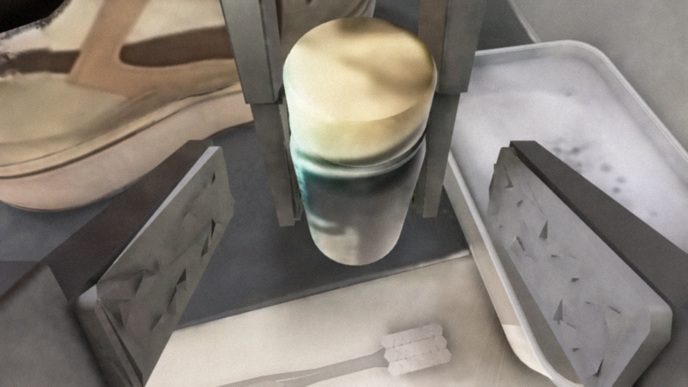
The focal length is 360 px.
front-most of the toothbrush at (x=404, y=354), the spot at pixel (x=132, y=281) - the spot at pixel (x=132, y=281)
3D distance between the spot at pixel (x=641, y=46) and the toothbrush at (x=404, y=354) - 211 mm
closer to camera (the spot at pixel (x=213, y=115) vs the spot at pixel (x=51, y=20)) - the spot at pixel (x=51, y=20)
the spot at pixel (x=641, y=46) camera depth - 202 mm
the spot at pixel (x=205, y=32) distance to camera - 181 mm
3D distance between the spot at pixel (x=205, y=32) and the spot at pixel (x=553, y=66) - 198 mm
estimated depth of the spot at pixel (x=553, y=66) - 218 mm
